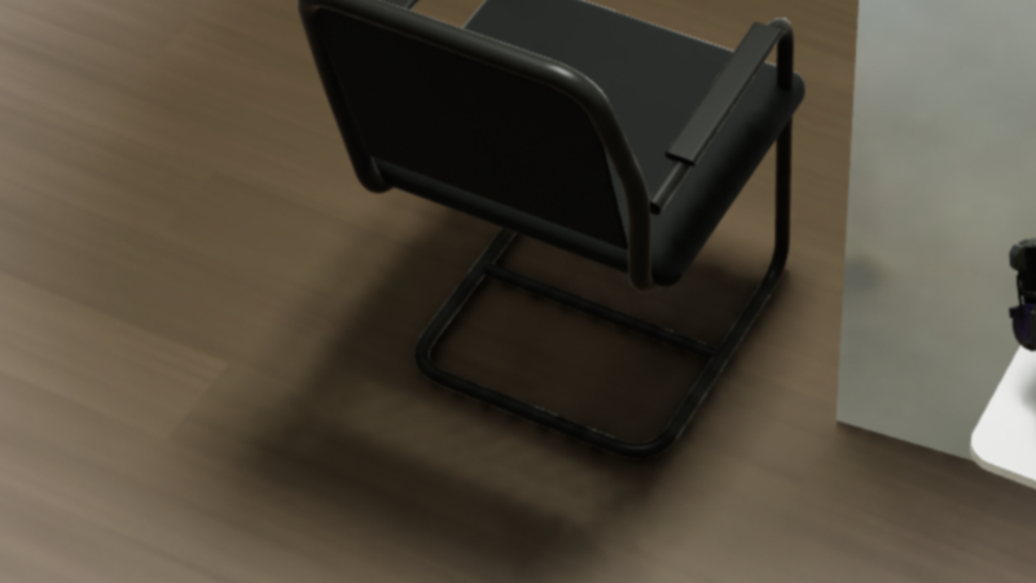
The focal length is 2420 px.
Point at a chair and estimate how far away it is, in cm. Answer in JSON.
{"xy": [573, 172], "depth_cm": 323.2}
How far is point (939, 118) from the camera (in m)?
3.278
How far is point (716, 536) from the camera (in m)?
3.697
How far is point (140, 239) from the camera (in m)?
4.084
